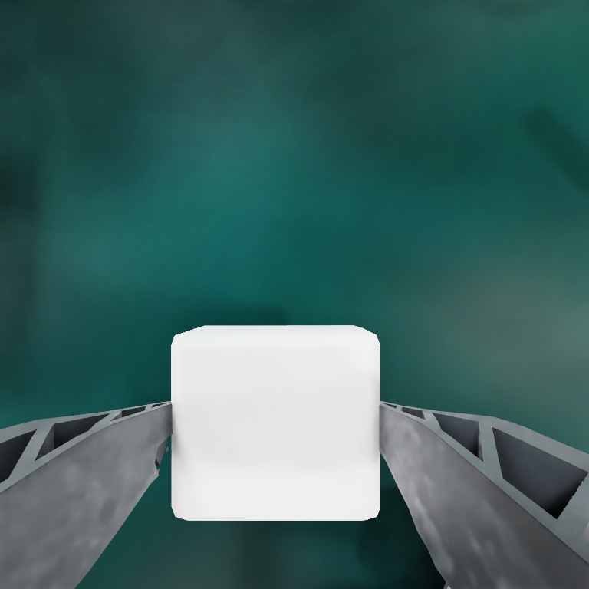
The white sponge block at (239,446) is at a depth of 7 centimeters.
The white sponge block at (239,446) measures 5 centimeters across.
